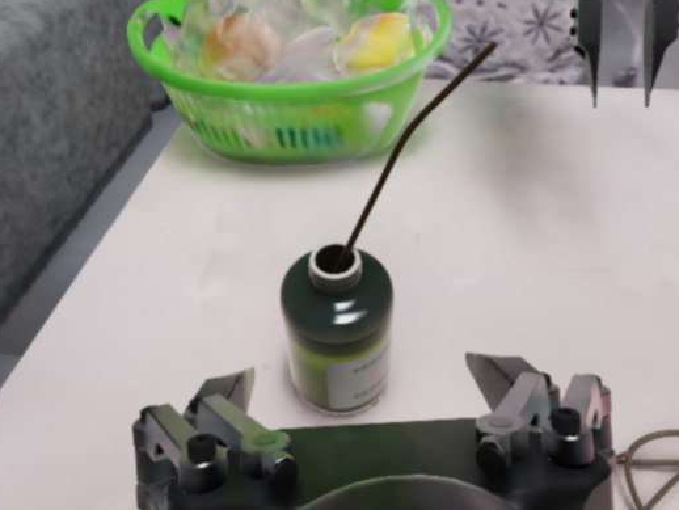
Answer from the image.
**Which is closest to the pincers, the green bottle or the green plastic basket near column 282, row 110?**
the green bottle

**How far forward until the jaws are level with point column 397, row 50? (in inches) A rough figure will do. Don't use digits.**
nine inches

**how far to point column 382, row 139 from the fingertips
(in inches) A rough figure will do. Don't use digits.**
eleven inches

**In this wrist-cam shot, should you move up or down to point straight at point column 367, row 85?**
up

